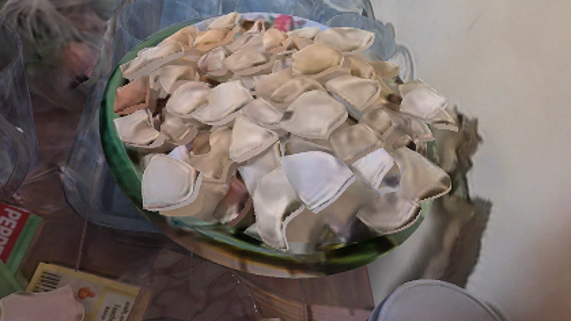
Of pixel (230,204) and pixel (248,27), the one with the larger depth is pixel (248,27).
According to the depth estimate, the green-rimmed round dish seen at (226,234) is 299 mm from the camera.
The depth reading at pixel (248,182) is 285 mm.
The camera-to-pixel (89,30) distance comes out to 444 mm.
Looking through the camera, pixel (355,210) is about 310 mm away.
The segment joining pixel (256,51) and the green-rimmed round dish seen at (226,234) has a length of 126 mm.
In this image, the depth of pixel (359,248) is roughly 310 mm.
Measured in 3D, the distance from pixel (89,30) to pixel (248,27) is 147 mm.
